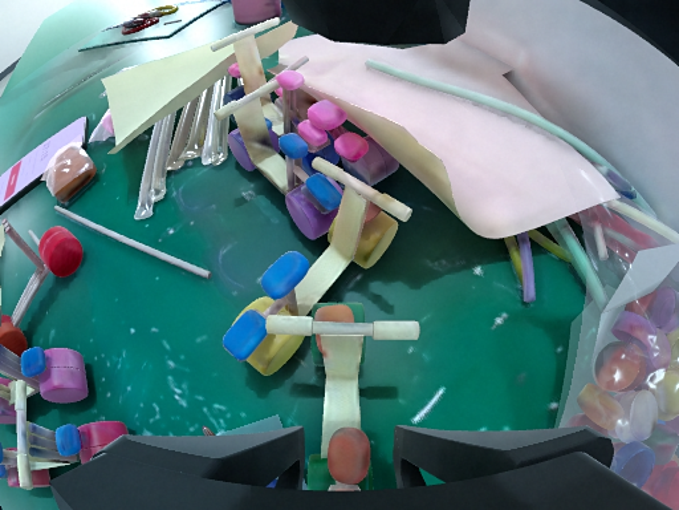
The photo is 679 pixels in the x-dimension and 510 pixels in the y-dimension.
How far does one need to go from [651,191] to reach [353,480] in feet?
0.977

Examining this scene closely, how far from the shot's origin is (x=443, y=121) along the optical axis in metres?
0.228

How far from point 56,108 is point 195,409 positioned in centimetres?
48.8

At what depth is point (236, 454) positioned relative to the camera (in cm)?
4.0

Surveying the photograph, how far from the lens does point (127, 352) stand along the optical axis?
0.540 ft

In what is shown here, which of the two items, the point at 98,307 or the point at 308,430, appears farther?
the point at 98,307

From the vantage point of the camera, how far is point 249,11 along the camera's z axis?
35.9cm

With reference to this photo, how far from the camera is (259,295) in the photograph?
18.5 cm

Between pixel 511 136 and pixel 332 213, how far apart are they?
153 millimetres

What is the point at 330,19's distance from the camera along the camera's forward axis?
1.9 cm

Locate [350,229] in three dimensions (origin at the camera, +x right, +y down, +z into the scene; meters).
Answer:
(0.005, -0.012, 0.155)

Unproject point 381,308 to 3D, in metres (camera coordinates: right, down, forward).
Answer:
(0.024, 0.031, 0.182)

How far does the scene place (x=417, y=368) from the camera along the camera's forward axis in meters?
0.165

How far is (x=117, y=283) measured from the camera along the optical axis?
0.187m

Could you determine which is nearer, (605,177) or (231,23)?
(605,177)

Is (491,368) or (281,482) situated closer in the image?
(281,482)

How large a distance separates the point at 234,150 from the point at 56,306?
18.4 cm
